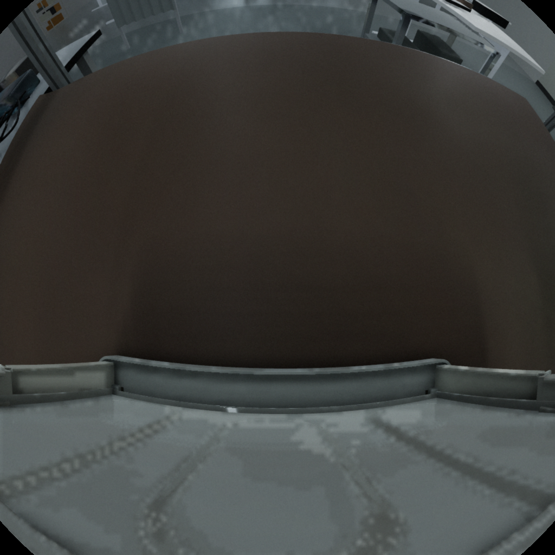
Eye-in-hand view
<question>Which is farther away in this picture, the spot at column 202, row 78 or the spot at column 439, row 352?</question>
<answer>spot at column 202, row 78</answer>
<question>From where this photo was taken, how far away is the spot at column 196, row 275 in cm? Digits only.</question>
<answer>19.8</answer>
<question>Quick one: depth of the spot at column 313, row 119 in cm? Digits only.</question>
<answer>23.9</answer>
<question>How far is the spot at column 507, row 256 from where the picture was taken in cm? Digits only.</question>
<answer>20.5</answer>
